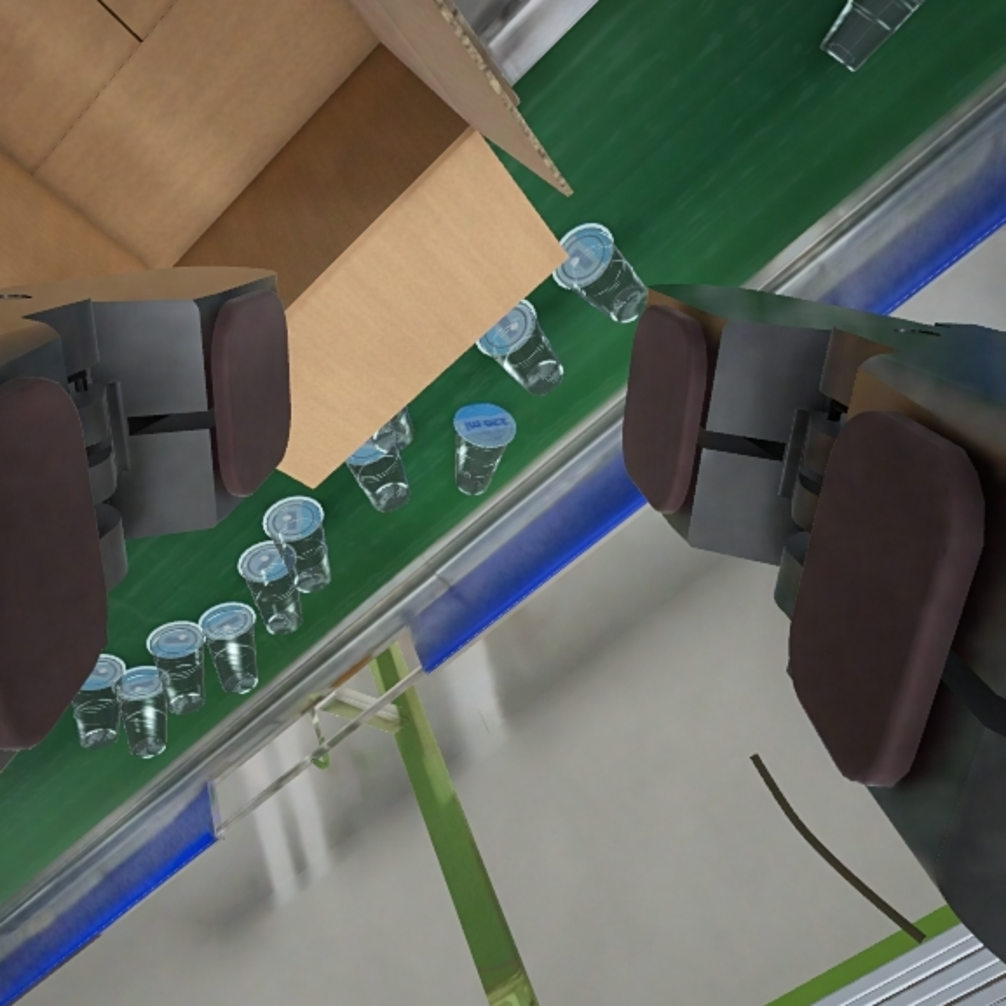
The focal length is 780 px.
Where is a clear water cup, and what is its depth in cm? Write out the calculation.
Location: (302, 515)
Opposite edges: (277, 547), (325, 541)
Size in the image = sqrt((325 - 277)^2 + (547 - 541)^2) = 48 px
Real size: about 4.8 cm
Distance = focal length * real size / size in the image = 780 * 4.8 / 48 = 78.0 cm
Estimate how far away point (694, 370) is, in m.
0.109
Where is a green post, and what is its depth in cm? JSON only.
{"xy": [471, 895], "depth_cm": 98.4}
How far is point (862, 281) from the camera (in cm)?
76.8
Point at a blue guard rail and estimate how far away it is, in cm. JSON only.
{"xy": [525, 574], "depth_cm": 86.4}
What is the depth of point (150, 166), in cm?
49.8
